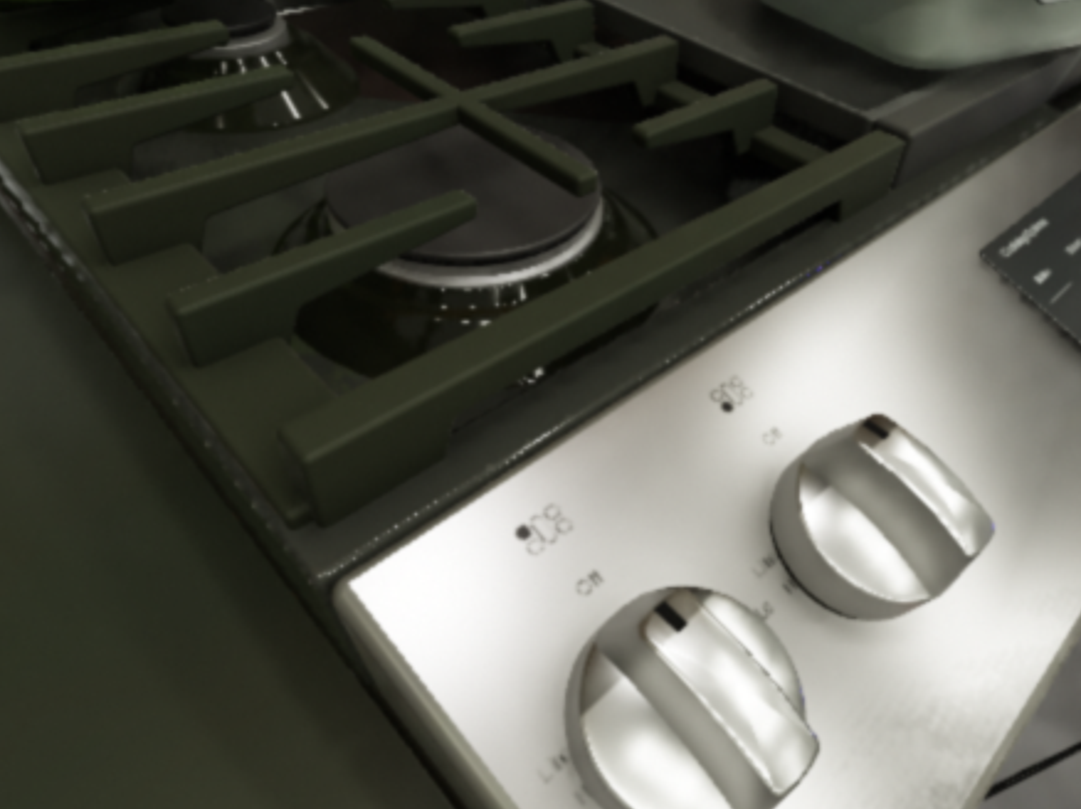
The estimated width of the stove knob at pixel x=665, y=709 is 4.5 centimeters.
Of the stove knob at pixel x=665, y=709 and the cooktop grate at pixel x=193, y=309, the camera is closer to the stove knob.
